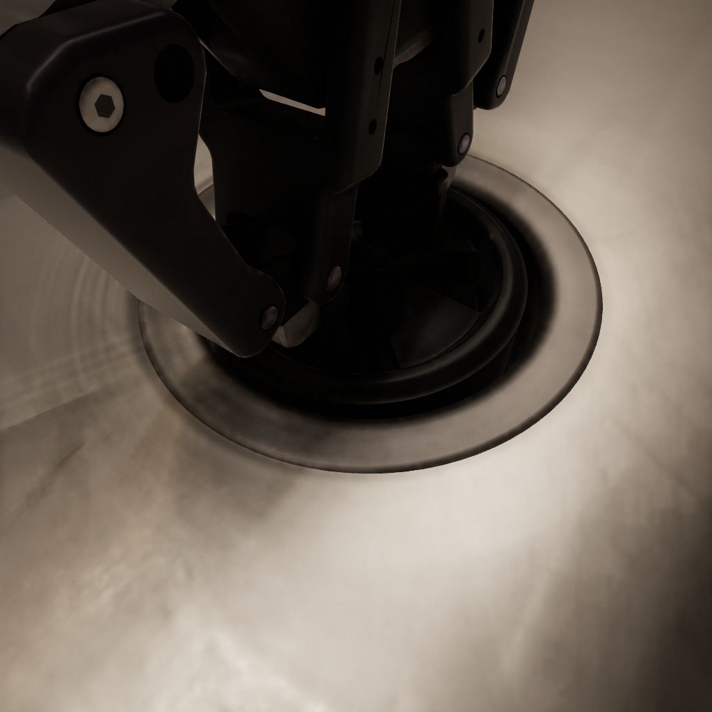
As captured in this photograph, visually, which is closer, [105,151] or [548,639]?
[105,151]

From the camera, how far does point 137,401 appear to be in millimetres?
124

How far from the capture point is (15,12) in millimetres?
59

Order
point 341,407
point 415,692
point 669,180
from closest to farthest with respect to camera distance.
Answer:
point 415,692 < point 341,407 < point 669,180

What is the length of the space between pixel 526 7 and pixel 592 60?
82 mm

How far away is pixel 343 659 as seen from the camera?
9.3cm

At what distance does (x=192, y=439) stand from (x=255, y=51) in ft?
0.237

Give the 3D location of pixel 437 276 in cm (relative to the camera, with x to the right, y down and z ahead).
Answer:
(2.2, -2.2, 15.9)

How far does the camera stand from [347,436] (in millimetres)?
118

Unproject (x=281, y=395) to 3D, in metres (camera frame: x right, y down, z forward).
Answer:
(-0.017, 0.009, 0.131)

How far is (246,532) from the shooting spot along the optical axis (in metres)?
0.106

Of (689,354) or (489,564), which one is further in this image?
(689,354)

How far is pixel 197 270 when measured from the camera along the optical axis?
0.263ft

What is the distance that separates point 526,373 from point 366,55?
0.073 meters

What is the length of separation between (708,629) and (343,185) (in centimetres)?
9.2

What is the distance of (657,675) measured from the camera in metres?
0.090

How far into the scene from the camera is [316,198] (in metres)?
0.100

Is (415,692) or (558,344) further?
(558,344)

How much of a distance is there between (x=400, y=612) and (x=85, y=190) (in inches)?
3.07

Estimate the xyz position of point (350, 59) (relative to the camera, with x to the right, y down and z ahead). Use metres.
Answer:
(-0.001, -0.042, 0.084)

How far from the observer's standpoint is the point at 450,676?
9.1 centimetres

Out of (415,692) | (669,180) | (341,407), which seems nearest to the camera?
(415,692)

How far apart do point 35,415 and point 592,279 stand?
13.0 cm
